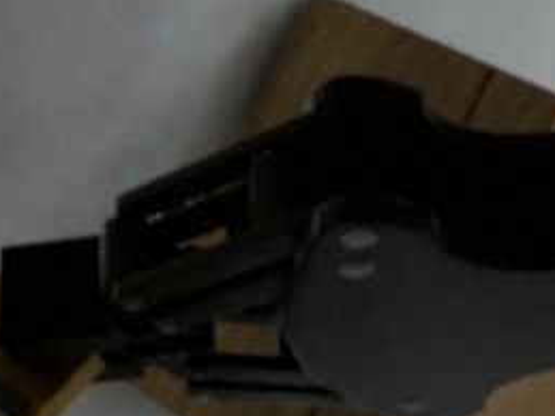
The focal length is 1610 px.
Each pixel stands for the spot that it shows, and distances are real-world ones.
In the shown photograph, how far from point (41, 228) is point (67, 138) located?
2.0cm

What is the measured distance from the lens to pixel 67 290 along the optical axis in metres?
0.266

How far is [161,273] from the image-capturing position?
9.58 inches

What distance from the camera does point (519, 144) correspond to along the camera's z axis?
0.810 feet

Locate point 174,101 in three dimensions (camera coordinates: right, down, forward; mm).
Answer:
(-22, -23, 353)

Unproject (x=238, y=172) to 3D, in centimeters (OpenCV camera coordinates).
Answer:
(-0.6, -0.5, 24.5)

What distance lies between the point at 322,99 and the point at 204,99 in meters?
0.131

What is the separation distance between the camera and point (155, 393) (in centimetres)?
36.5

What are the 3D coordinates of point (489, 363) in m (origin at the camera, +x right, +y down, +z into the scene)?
(0.036, 0.026, 0.270)

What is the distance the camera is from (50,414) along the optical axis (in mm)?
268

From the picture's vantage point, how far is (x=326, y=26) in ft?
1.198

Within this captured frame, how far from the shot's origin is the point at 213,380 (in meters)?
0.285

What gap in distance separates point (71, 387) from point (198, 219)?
3.7cm

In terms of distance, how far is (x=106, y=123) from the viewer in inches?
13.37

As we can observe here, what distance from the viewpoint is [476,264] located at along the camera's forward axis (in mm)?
235
